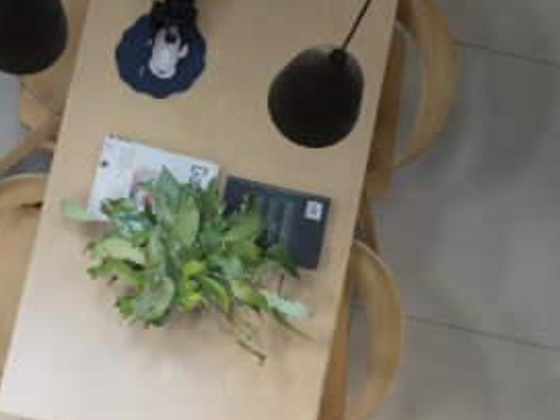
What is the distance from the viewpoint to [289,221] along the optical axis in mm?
4134

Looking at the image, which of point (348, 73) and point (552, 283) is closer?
point (348, 73)

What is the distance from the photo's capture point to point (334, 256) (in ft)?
13.65

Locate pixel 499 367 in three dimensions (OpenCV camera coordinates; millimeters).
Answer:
(592, 426, 4935)

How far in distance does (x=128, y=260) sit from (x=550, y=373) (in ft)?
5.31

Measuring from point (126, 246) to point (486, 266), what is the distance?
152.0 cm

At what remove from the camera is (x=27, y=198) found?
4238mm

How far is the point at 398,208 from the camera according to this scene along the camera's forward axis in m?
5.00

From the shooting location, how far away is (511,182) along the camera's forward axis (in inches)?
199.57

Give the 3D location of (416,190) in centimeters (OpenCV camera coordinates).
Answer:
(37.5, -5.3, 502.4)

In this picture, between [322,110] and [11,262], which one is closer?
[322,110]

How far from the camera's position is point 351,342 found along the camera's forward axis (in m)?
4.89

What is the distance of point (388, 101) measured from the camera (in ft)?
15.07

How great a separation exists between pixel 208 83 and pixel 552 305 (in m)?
1.32

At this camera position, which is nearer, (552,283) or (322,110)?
(322,110)

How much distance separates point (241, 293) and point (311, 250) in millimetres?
434

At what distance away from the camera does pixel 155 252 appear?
3.76 metres

